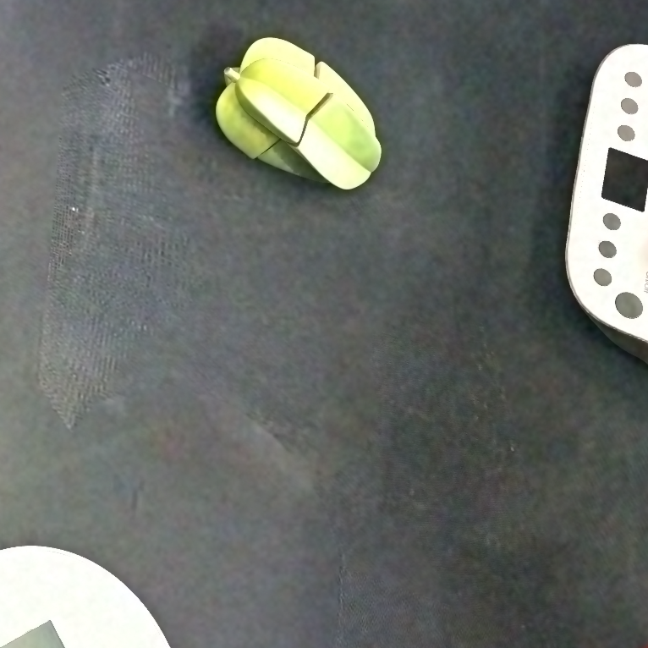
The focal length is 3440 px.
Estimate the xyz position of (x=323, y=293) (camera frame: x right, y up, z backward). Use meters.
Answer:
(0.000, 0.013, -1.412)

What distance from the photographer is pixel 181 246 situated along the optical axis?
1375mm

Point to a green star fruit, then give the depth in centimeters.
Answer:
(287,79), 138.4 centimeters

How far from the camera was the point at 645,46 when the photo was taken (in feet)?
5.05

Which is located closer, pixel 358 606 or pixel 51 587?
pixel 51 587

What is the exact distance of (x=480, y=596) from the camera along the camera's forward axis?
55.38 inches

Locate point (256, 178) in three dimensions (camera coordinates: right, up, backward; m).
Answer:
(-0.028, 0.060, -1.412)

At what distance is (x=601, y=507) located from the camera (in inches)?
57.69

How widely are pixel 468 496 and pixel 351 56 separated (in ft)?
0.65

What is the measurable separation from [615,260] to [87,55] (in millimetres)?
256

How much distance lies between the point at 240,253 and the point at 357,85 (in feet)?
0.37

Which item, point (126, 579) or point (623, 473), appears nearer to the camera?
point (126, 579)

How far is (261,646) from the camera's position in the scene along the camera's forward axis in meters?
1.33

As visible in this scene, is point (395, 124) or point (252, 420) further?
point (395, 124)

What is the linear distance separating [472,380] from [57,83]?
0.726ft

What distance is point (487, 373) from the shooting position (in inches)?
57.17

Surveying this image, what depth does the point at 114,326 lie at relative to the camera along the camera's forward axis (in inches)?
52.79

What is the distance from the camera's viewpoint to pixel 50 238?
133.6 centimetres
